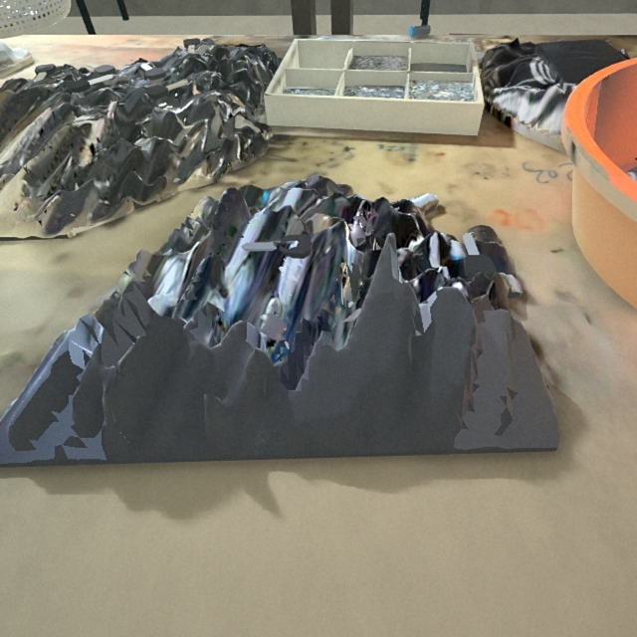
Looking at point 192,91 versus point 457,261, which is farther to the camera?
point 192,91

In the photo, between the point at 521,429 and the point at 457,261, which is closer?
the point at 521,429

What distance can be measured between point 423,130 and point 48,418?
43.0 cm

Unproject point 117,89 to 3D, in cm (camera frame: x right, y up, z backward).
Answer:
(-20.5, 23.4, -45.8)

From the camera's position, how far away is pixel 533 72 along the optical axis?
47.5cm

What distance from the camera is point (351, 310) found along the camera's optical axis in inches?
11.12

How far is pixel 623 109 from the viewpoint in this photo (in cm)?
38.3

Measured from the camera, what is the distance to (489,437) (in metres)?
0.235

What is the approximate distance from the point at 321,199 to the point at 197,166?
0.154 metres

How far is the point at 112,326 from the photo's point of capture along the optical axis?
0.241 meters

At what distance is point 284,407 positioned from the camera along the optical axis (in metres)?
0.239

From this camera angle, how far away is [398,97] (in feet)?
1.651

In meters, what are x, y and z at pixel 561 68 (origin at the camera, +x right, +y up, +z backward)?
(0.254, 0.262, -0.468)

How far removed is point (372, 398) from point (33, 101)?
446 millimetres

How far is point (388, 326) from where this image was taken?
0.239 meters

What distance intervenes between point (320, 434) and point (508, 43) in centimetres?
59.9

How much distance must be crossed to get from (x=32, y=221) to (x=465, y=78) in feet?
1.536

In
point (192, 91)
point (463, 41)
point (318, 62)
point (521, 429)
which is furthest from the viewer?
point (463, 41)

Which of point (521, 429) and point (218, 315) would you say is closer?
point (521, 429)

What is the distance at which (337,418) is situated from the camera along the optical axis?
0.754 feet

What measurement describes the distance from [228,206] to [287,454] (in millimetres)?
165

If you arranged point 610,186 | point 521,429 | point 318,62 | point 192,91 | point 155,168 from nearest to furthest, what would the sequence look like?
point 521,429 < point 610,186 < point 155,168 < point 192,91 < point 318,62

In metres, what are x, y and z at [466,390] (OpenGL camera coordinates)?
(0.077, -0.037, -0.232)
